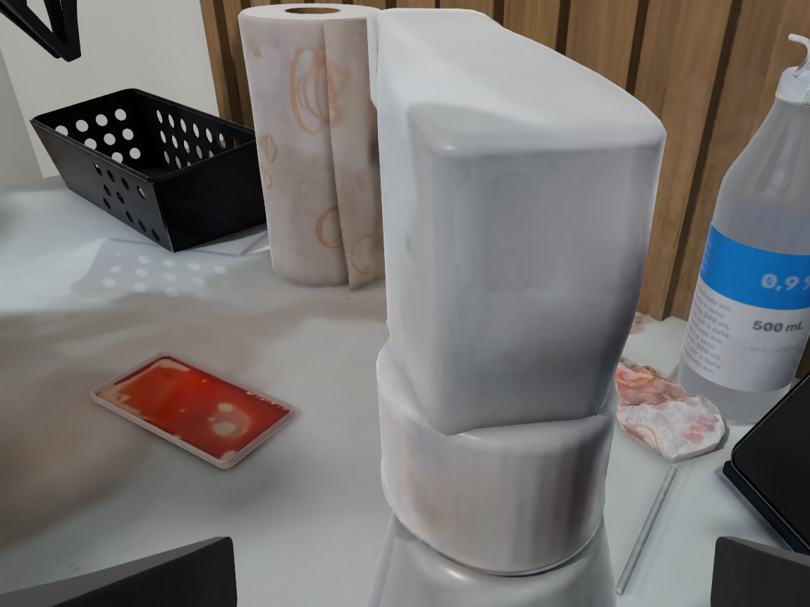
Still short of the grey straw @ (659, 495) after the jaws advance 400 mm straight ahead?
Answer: no
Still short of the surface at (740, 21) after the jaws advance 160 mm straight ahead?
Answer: yes
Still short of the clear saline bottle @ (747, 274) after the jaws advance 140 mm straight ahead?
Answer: yes
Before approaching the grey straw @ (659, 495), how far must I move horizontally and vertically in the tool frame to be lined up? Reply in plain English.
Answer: The sideways and vertical offset from the gripper's axis to the grey straw @ (659, 495) is 10.9 cm right and 9.5 cm down.
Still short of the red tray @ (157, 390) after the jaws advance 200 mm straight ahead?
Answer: yes
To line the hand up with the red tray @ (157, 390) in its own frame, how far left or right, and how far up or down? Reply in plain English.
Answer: To center the red tray @ (157, 390) on the tool axis, the gripper moves 19.6 cm left and 6.1 cm down.
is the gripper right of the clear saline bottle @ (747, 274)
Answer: no
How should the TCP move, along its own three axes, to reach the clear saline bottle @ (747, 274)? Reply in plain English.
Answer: The hand-frame displacement from the fingertips to the clear saline bottle @ (747, 274) is 15.8 cm right, 2.1 cm up and 25.3 cm forward.
